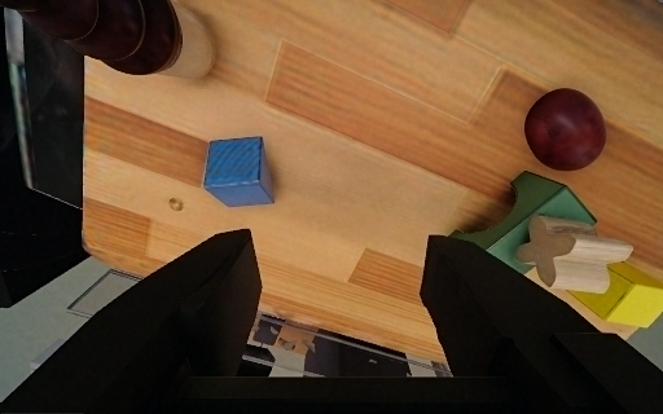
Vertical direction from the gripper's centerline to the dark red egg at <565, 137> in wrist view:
Up.
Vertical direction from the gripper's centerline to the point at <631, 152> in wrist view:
Up.
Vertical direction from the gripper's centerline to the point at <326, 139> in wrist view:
Up.
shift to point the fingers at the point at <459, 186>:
Right 7.2 cm; up 0.0 cm.
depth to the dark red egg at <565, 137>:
12.2 cm.
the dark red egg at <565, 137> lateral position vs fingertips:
Right 11.1 cm.
